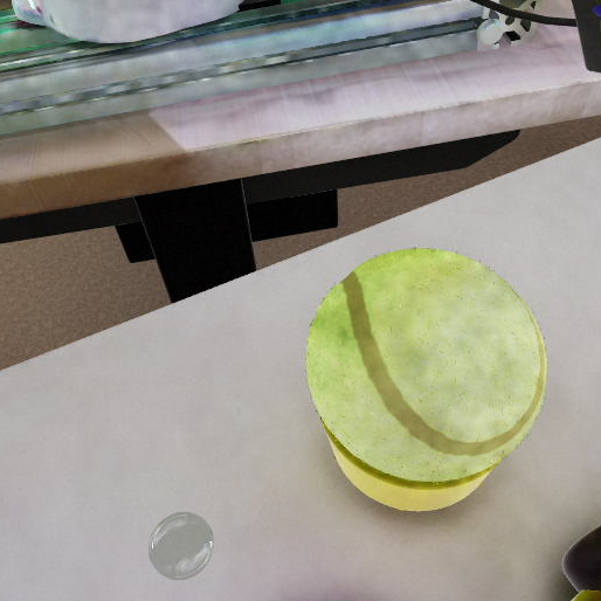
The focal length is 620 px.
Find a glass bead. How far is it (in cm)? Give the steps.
Position in the image: (171, 546)
Edge pixels: (181, 512), (181, 579)
Span in the image = 579 - 512 = 67 px
Actual span: about 2.0 cm
Distance = focal length * actual span / span in the image = 620 * 2.0 / 67 = 18.5 cm
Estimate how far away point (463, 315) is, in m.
0.14
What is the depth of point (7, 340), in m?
1.42
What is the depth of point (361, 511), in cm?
20.2
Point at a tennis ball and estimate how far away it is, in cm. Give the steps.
Position in the image: (471, 354)
Edge pixels: (322, 300), (529, 429)
Span in the image = sqrt((529 - 322)^2 + (429 - 300)^2) = 244 px
Actual span: about 6.0 cm
Distance = focal length * actual span / span in the image = 620 * 6.0 / 244 = 15.2 cm
